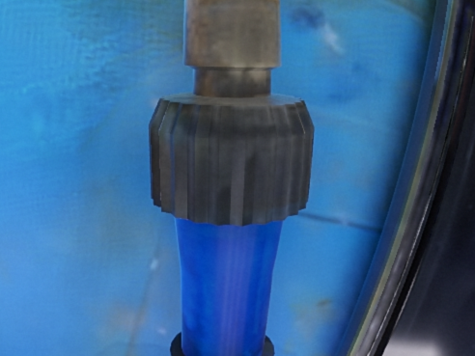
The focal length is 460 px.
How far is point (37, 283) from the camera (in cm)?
9.0
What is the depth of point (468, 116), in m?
0.08
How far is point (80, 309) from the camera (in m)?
0.09
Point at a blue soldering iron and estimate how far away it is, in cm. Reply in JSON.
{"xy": [207, 153], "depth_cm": 4.2}
